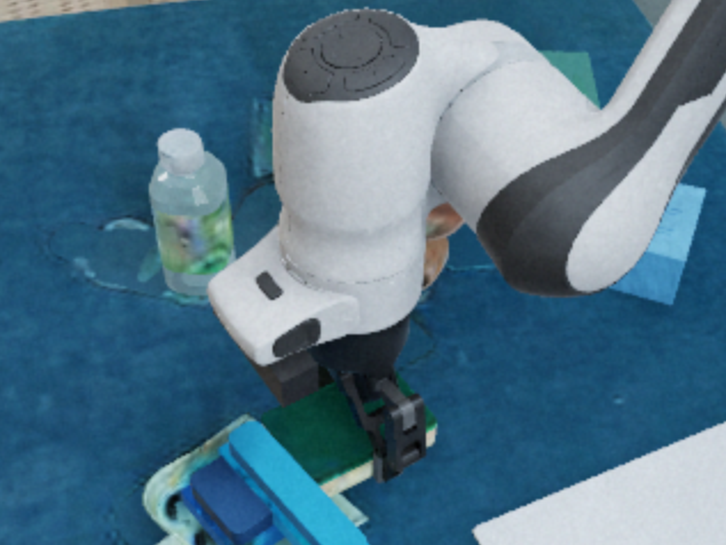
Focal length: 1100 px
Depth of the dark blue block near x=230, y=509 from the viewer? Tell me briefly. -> The dark blue block near x=230, y=509 sits 735 millimetres from the camera.
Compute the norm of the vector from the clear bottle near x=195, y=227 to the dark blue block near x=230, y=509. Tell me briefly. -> The clear bottle near x=195, y=227 and the dark blue block near x=230, y=509 are 237 millimetres apart.
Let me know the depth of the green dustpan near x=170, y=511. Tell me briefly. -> The distance from the camera to the green dustpan near x=170, y=511 is 775 millimetres.
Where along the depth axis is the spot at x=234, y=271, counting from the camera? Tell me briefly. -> The estimated depth of the spot at x=234, y=271 from the camera is 661 millimetres.
